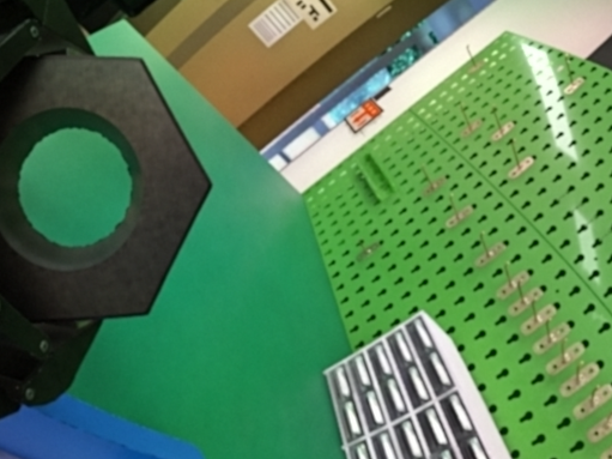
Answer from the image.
**Guess how far pixel column 158, row 416 is from the lens. Measure in centimetres.**
37.1

**Okay, pixel column 191, row 118 versus pixel column 0, row 61: which one's closer to the camera?**
pixel column 0, row 61

**How far is pixel column 152, row 336 from where the picture was taken? Measure in centimetres.**
44.1

**Compare the depth of pixel column 502, row 414 and pixel column 576, row 168; which is closer to the camera?**
pixel column 502, row 414

**I'd like to know the distance between pixel column 0, row 61 and pixel column 158, row 416. Measure in centimetres.**
38.6

**What's the depth of pixel column 32, row 381 in this frame? Measure in centimetres.**
9.0

